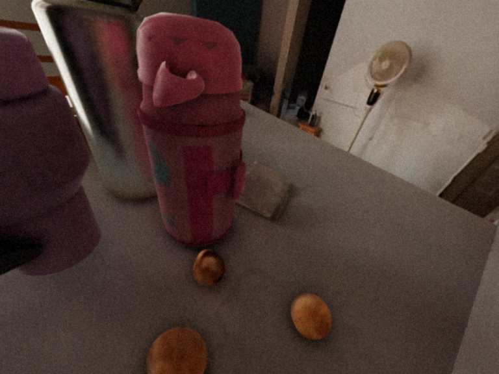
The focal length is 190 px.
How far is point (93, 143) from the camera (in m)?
0.221
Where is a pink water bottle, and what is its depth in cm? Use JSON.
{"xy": [190, 174], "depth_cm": 16.0}
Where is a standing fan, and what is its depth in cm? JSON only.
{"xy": [388, 65], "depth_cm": 142.4}
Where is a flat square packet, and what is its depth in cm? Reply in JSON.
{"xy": [264, 191], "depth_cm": 29.3}
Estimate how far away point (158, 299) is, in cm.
17.7
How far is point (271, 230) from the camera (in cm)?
25.9
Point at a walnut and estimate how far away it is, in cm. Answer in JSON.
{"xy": [311, 306], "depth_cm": 16.6}
